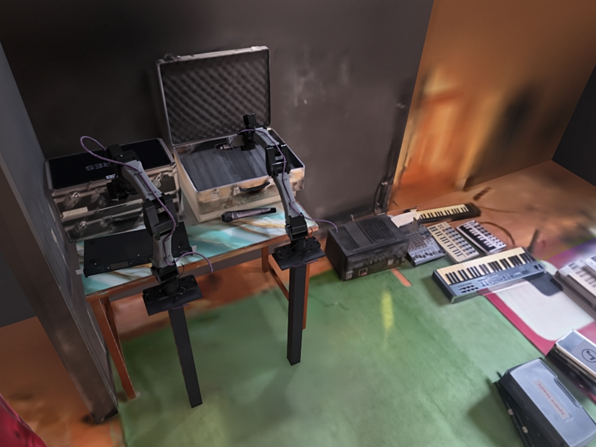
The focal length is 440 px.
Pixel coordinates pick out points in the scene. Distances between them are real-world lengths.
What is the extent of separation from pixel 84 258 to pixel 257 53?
46.81 inches

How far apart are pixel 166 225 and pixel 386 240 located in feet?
5.631

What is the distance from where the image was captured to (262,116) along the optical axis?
2278mm

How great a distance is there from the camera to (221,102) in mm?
2122

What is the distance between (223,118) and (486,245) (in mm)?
2055

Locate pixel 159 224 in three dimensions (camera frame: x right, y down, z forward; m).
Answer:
(-0.442, 0.005, 1.396)

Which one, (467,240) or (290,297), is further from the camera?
(467,240)

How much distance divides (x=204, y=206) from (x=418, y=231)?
177.2 cm

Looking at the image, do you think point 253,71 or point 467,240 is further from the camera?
point 467,240

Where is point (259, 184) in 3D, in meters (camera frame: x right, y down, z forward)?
(-0.172, -0.177, 1.976)

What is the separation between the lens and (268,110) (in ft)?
7.437

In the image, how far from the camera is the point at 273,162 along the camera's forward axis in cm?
182.6

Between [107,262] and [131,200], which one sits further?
[131,200]

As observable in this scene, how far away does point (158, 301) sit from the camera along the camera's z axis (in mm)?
1673

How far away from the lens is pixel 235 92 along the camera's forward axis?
212.3cm

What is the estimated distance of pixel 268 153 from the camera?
5.946ft

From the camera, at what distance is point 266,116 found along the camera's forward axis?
90.05 inches
